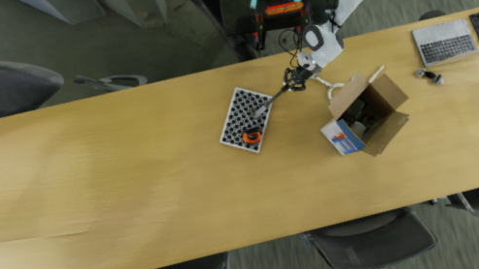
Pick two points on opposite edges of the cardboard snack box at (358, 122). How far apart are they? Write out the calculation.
True size ≈ 39.5 cm
Edges: (336, 148), (394, 83)
Size in the image = √((394 - 336)² + (148 - 83)²) = 87 px
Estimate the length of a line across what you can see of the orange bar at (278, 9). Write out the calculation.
True size ≈ 22.3 cm
Edges: (262, 13), (305, 4)
Size in the image = √((305 - 262)² + (13 - 4)²) = 44 px
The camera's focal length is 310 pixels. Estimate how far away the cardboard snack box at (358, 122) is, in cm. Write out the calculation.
Depth = focal length · true size / size in the image = 310 · 39.5 / 87 = 140.7 cm
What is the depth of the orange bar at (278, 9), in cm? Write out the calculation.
Depth = focal length · true size / size in the image = 310 · 22.3 / 44 = 157.1 cm
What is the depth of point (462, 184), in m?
1.533
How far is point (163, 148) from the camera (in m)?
1.539
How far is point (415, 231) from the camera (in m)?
1.391
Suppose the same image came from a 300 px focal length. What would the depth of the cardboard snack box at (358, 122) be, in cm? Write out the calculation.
Depth = focal length · true size / size in the image = 300 · 39.5 / 87 = 136.2 cm
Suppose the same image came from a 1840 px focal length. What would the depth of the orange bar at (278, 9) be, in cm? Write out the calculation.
Depth = focal length · true size / size in the image = 1840 · 22.3 / 44 = 932.5 cm
